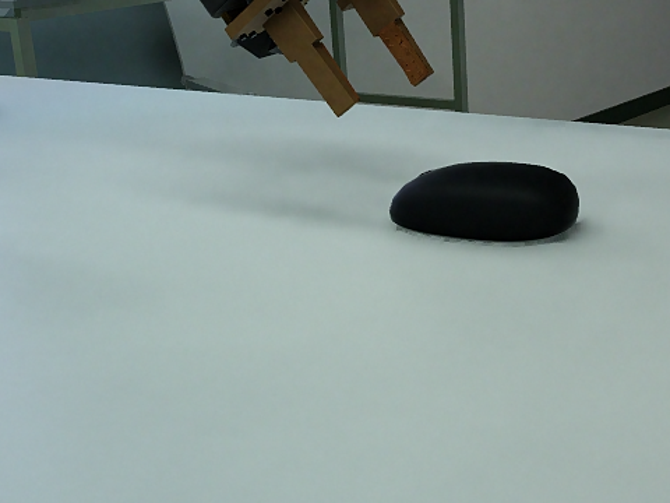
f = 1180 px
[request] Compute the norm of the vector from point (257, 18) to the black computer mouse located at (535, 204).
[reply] roughly 161 millimeters
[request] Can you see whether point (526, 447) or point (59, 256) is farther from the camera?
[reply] The more distant is point (59, 256).
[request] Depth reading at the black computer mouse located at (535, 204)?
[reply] 564 millimeters or so.
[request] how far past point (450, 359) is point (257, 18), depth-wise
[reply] 131 millimeters behind.
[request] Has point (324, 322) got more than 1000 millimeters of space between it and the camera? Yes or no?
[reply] No.
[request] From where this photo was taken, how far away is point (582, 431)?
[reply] The depth is 376 millimeters.
